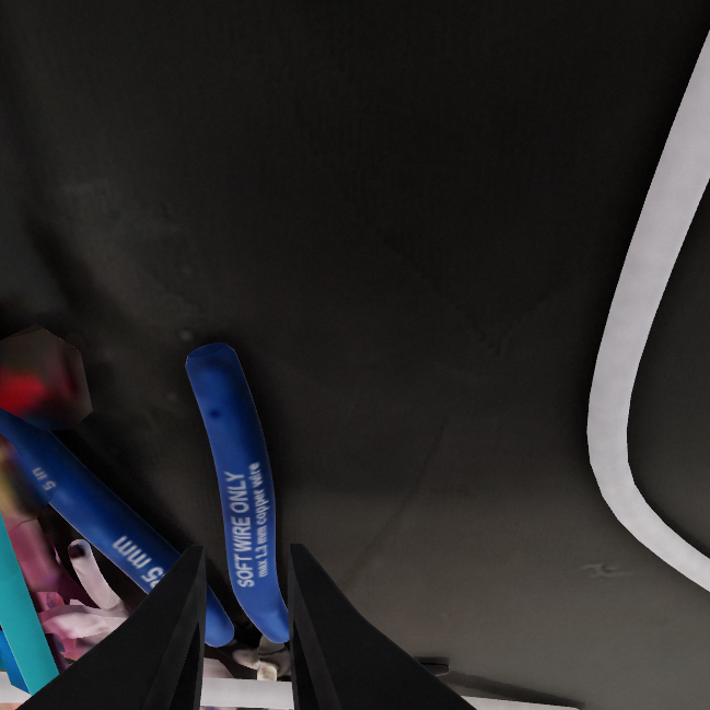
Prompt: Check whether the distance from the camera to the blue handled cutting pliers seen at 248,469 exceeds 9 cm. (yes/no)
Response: yes

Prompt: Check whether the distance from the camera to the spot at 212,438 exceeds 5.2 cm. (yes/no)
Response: yes

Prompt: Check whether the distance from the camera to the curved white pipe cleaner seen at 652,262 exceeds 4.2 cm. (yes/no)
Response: yes

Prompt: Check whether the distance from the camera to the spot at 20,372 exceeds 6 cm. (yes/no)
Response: yes

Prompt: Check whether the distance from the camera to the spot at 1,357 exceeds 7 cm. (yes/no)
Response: yes

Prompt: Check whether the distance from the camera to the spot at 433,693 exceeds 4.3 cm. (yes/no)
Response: yes

